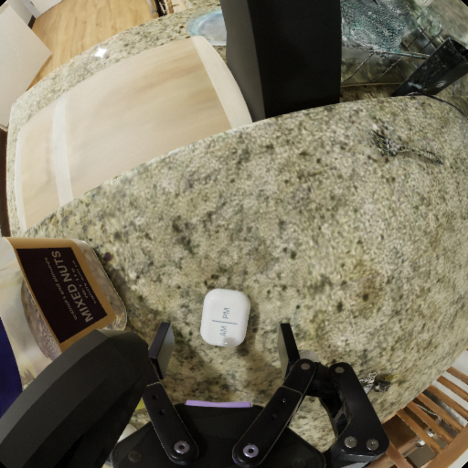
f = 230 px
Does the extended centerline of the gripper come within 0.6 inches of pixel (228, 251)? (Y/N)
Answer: N.
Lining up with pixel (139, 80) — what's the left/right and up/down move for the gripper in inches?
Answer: 6.5 inches left / 11.7 inches up.
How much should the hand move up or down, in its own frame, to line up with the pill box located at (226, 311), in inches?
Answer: 0.5 inches down.
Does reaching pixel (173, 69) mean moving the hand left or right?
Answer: Left.
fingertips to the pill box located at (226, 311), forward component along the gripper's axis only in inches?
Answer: 1.7 inches.
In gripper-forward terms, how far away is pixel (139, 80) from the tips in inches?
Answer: 9.7 inches.
